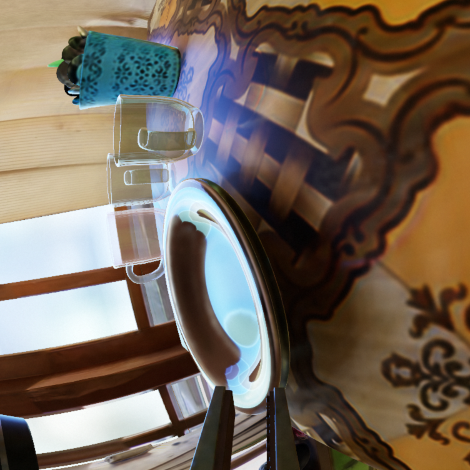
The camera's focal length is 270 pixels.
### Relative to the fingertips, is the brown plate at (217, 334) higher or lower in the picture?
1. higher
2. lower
1. higher

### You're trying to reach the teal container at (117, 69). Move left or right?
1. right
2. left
2. left

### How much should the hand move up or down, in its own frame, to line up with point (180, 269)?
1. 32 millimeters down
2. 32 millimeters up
1. 32 millimeters down

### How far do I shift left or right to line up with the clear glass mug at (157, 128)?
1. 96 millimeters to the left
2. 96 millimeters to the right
1. 96 millimeters to the left

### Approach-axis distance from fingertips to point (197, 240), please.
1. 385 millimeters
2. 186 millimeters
2. 186 millimeters

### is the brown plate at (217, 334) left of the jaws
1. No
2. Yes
2. Yes

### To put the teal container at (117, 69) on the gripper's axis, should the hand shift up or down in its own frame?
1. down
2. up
2. up

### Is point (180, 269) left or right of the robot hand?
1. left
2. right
1. left

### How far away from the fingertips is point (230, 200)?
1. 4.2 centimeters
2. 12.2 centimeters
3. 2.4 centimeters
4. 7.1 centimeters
2. 12.2 centimeters

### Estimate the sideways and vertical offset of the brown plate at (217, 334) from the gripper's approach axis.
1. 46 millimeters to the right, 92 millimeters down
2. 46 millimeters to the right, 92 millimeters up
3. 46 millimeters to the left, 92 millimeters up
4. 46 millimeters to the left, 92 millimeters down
4. 46 millimeters to the left, 92 millimeters down

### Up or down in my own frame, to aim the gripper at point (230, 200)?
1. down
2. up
2. up

